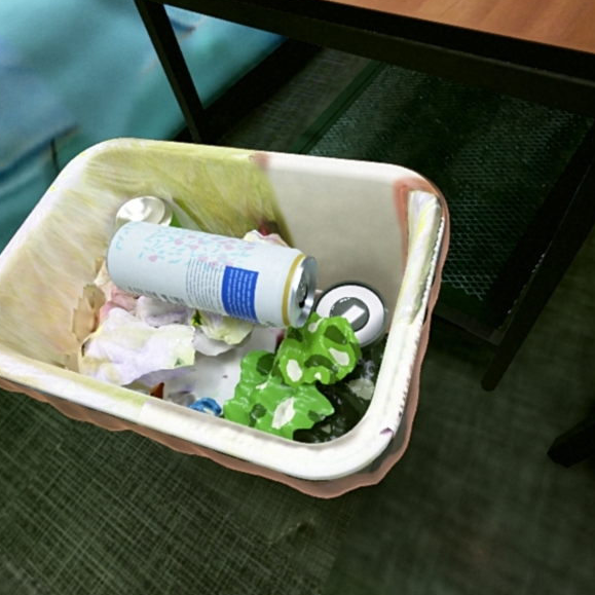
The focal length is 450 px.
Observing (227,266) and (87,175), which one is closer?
(227,266)

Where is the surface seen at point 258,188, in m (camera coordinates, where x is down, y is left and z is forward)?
(-0.092, 0.033, 0.378)

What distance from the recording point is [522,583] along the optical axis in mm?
499

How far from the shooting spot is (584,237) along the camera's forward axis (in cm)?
32.4

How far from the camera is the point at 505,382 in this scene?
0.609 metres

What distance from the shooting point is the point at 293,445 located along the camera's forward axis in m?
0.244

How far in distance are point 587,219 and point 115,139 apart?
38.9 centimetres

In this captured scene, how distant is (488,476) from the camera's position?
0.557 metres

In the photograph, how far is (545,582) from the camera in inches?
19.51

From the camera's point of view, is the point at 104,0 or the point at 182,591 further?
the point at 104,0

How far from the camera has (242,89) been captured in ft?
3.403

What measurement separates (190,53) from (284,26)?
487 mm

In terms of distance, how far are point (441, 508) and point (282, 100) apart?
0.853 m

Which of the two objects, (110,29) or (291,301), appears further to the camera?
(110,29)

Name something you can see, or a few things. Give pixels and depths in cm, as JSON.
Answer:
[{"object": "green packet", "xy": [296, 356], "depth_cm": 34.9}, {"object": "white can", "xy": [190, 274], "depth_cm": 30.9}, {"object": "tissue wad", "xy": [133, 340], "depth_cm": 33.2}]

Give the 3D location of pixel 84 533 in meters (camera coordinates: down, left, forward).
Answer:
(0.323, 0.290, 0.609)

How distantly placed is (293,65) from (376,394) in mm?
997

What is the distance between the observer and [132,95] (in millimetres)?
720
